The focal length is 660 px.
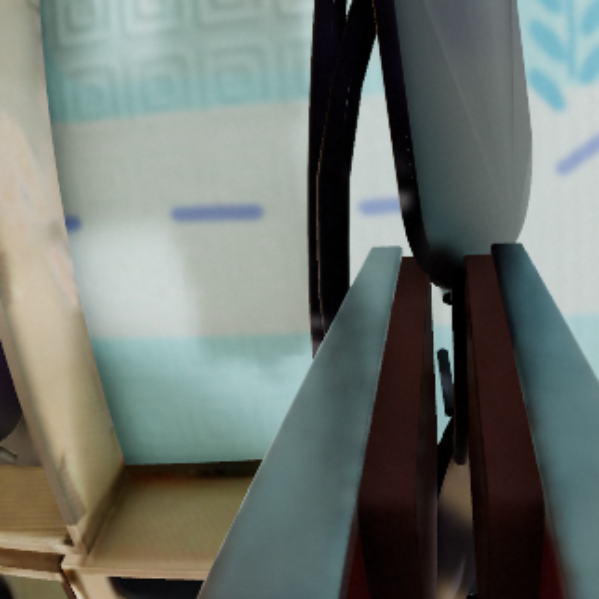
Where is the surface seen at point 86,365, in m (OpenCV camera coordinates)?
(-0.072, 0.023, 0.213)

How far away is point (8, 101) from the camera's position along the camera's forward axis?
16.7 cm

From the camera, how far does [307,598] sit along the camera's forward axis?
0.026 m

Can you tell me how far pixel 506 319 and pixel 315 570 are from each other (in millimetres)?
30

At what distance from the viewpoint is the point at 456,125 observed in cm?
6.6

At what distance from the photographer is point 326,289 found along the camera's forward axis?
0.072 metres

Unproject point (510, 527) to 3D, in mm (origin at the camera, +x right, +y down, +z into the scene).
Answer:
(10, 12, 31)

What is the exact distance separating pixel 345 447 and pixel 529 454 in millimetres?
10

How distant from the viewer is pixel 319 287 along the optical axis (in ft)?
0.240

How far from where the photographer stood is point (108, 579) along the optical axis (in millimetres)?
214

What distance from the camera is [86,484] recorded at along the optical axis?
203 millimetres

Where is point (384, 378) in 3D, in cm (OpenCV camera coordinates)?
(0.6, 0.5, 4.5)

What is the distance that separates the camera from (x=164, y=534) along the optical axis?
20.2 cm

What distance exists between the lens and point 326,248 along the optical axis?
0.230 feet
